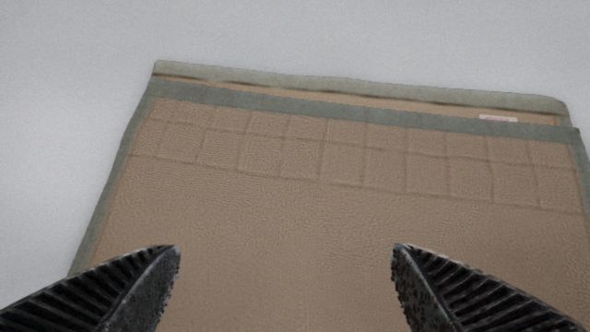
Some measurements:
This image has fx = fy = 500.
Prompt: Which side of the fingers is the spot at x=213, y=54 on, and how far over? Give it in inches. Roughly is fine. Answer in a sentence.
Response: Lining my fingers up with the spot at x=213, y=54 takes a sideways move of 3in to the left.

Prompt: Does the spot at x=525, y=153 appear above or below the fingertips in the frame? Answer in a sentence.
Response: In the frame, the spot at x=525, y=153 is above the fingertips.

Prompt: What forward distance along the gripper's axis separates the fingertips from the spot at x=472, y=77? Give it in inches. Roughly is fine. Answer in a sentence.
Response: The spot at x=472, y=77 lies ahead of the gripper tips, along the gripper axis, by 11in.

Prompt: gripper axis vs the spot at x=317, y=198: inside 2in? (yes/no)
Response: no

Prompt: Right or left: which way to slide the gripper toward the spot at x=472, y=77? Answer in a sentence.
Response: Relative to the gripper, the spot at x=472, y=77 is on the right.

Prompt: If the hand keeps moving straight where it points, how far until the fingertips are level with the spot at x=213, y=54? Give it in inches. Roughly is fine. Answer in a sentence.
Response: Along the gripper's pointing direction, the spot at x=213, y=54 lies ahead of the fingertips by 12in.

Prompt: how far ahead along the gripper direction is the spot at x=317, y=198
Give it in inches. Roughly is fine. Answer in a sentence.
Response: Measured along the approach axis, the fingertips are short of the spot at x=317, y=198 by 6in.

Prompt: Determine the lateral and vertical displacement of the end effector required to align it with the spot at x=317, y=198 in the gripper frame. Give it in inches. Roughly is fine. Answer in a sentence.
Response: The alignment correction needed for the spot at x=317, y=198 in gripper coordinates is 1in to the right and 3in down.

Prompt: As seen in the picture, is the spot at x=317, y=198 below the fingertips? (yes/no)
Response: No.

